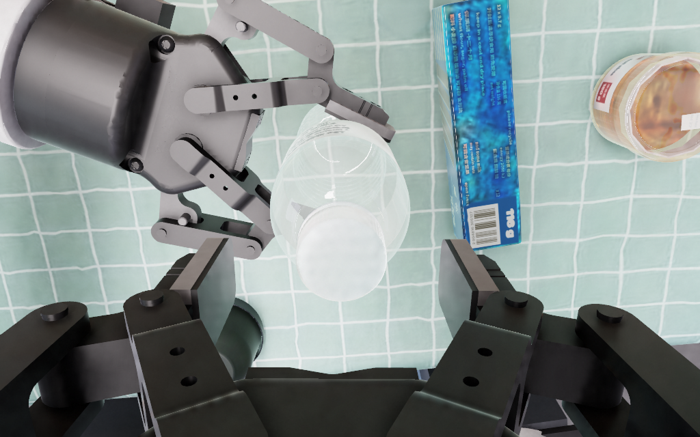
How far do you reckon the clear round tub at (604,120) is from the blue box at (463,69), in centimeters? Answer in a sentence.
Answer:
A string stretched from the clear round tub at (604,120) to the blue box at (463,69) would measure 13.7 cm.
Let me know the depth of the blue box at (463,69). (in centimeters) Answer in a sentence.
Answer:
Relative to the camera, the blue box at (463,69) sits at a depth of 39.1 cm.
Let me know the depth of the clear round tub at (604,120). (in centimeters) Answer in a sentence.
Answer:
The camera is separated from the clear round tub at (604,120) by 42.8 cm.
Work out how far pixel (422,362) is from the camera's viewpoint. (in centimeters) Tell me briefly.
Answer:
The picture puts pixel (422,362) at a depth of 53.6 cm.
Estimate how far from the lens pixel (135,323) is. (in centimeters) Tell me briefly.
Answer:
Pixel (135,323) is at a depth of 10.2 cm.
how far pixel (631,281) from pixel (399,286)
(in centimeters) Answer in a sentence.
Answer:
A straight line from pixel (631,281) to pixel (399,286) would be 23.8 cm long.
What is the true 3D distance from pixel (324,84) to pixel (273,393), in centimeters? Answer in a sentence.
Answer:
In the real scene, pixel (324,84) and pixel (273,393) are separated by 18.6 cm, point to point.
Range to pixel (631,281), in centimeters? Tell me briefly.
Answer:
Along the camera's viewing axis, pixel (631,281) is 51.2 cm out.
